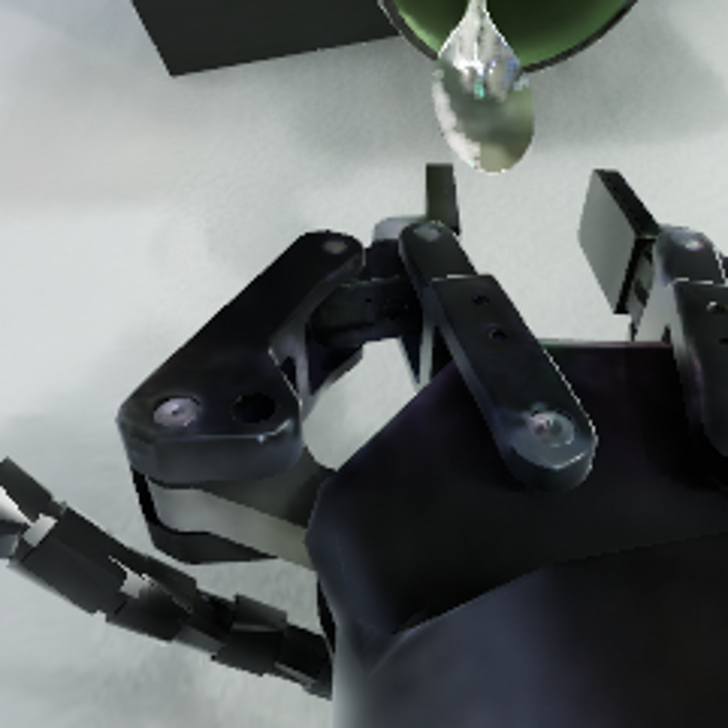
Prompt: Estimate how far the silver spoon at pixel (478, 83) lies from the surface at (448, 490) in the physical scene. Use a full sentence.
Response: Measured in 3D, the distance from the surface at (448, 490) to the silver spoon at pixel (478, 83) is 16.2 centimeters.

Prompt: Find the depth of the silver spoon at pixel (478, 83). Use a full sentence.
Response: The depth of the silver spoon at pixel (478, 83) is 19.4 centimeters.

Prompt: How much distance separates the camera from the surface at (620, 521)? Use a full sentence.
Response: The estimated depth of the surface at (620, 521) from the camera is 7.2 centimeters.

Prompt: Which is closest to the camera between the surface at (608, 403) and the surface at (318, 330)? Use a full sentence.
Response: Looking at the surface at (608, 403) and the surface at (318, 330), what sits nearer the lens is the surface at (608, 403).

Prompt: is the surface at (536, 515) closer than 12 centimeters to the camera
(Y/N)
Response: Y.

